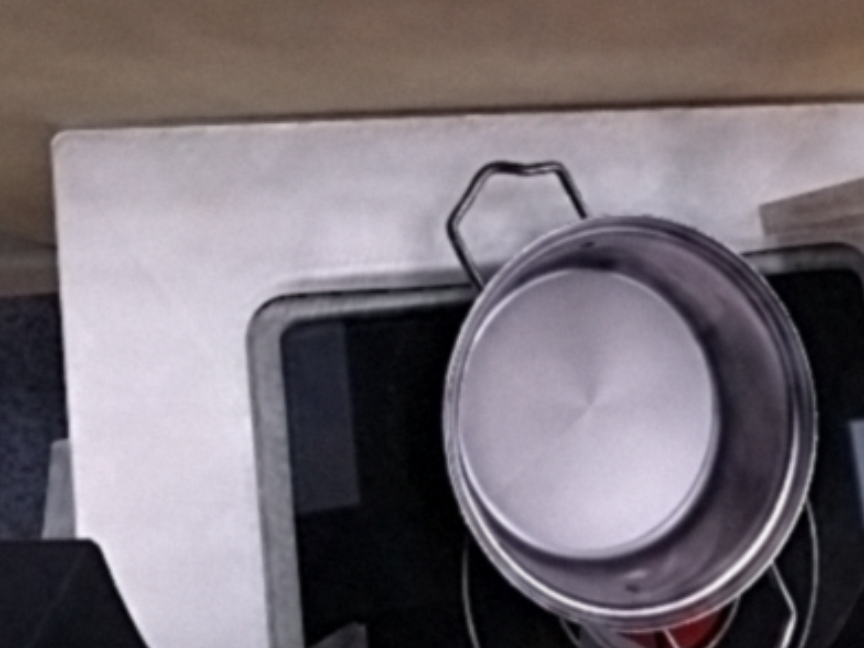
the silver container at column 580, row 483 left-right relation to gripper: right
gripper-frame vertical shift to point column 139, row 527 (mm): 22 down
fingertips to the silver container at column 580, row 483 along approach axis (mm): 72
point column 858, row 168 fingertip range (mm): 196
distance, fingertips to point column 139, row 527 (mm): 93
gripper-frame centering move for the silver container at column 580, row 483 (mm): 31 to the right and 28 down
